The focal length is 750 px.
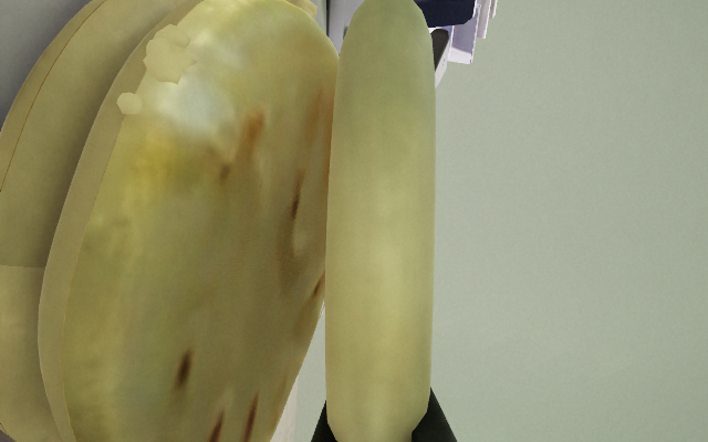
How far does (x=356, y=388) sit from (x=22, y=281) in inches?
2.08

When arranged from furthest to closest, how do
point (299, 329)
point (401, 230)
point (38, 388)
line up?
point (299, 329), point (38, 388), point (401, 230)

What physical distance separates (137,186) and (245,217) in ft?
0.090

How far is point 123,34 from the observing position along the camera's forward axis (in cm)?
12.1

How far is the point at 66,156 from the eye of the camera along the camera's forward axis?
113mm

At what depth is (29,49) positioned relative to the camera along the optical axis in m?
0.120

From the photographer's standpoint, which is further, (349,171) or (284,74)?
(284,74)

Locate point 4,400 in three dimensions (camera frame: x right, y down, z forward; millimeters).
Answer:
(-55, 28, 117)

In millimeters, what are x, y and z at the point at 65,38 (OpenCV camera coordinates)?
(-46, -29, 118)

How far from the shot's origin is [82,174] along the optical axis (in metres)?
0.102

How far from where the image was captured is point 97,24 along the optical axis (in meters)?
0.120

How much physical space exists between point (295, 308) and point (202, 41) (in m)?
0.073

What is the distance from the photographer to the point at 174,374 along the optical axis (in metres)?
0.113

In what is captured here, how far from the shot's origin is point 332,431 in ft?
0.354

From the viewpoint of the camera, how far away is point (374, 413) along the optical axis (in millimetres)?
99

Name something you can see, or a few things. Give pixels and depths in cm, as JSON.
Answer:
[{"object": "yellow flatbread", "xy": [389, 223], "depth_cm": 9.6}]

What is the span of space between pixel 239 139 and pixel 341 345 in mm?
38

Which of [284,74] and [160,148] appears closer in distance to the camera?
[160,148]
